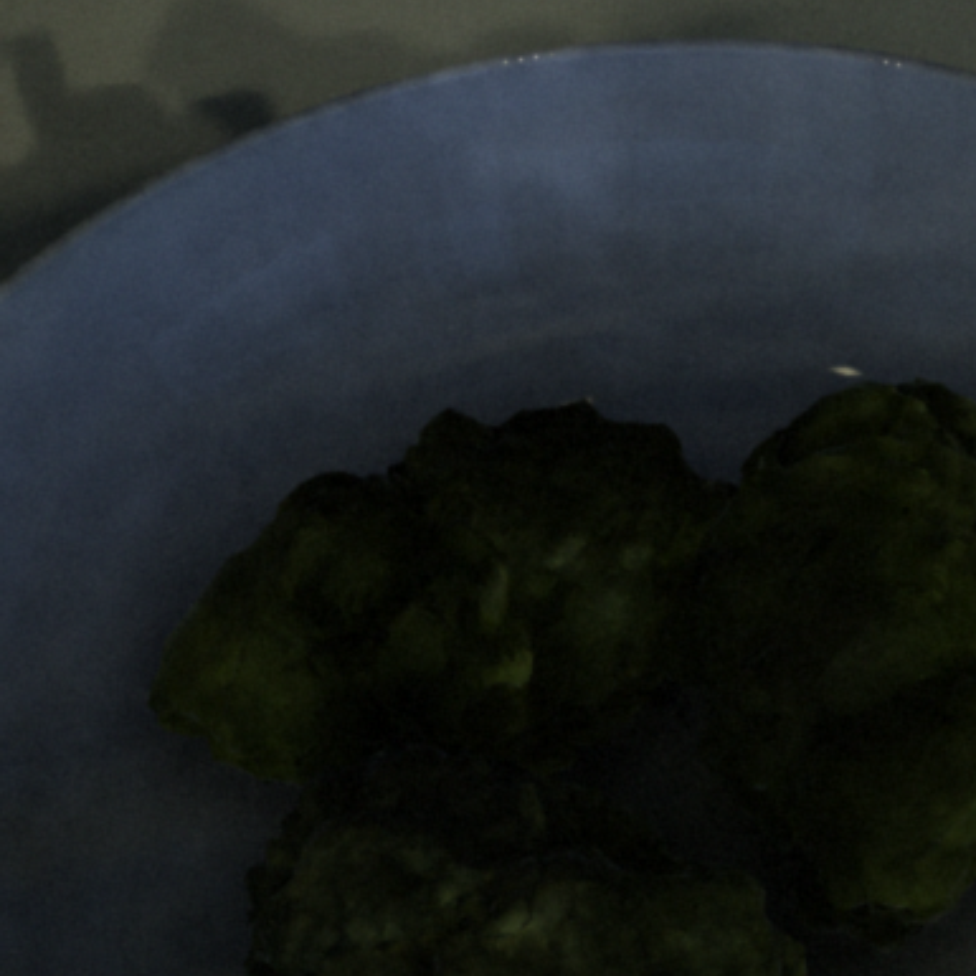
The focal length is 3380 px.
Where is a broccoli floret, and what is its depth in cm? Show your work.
Pixel: (328, 655)
Opposite edges: (198, 599), (679, 584)
Size in the image = √((679 - 198)² + (599 - 584)²) = 481 px
Real size ≈ 5.5 cm
Depth = focal length · real size / size in the image = 3380 · 5.5 / 481 = 38.6 cm
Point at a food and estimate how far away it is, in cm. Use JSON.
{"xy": [868, 713], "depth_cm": 35.4}
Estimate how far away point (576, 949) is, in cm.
33.3
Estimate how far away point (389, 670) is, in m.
0.375
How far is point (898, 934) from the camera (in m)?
0.365
